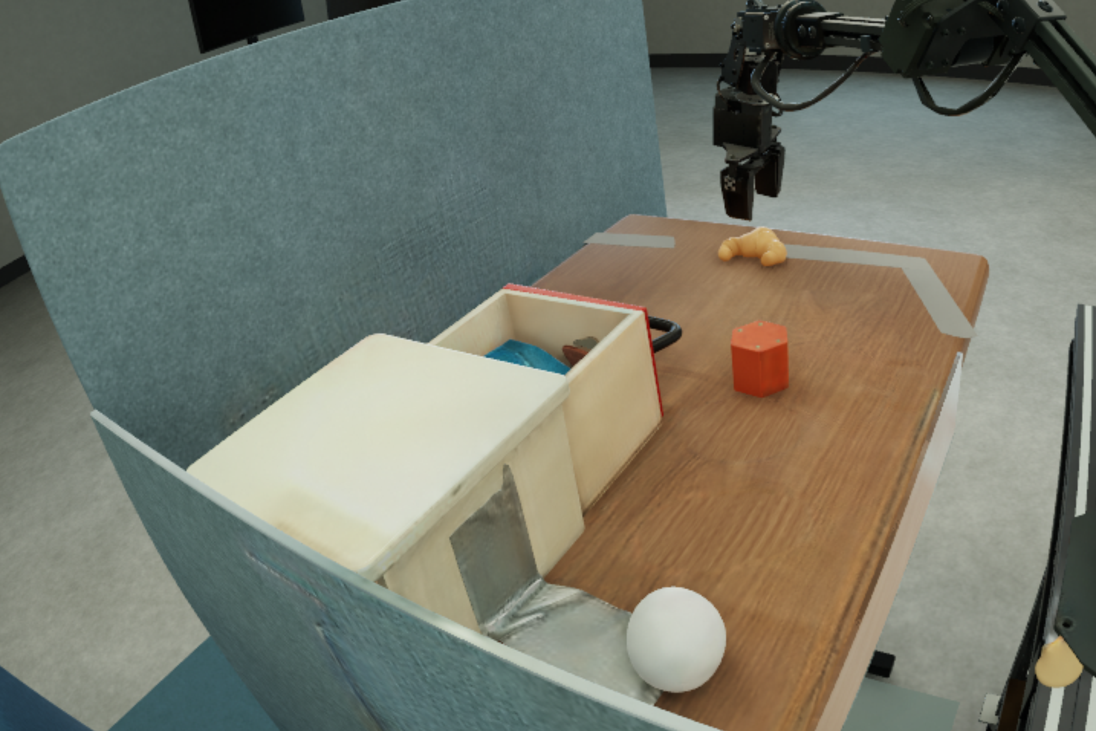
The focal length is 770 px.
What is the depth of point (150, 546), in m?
1.426
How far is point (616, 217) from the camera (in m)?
0.874
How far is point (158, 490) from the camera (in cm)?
34.9
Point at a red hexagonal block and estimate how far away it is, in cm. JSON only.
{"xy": [754, 363], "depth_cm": 52.9}
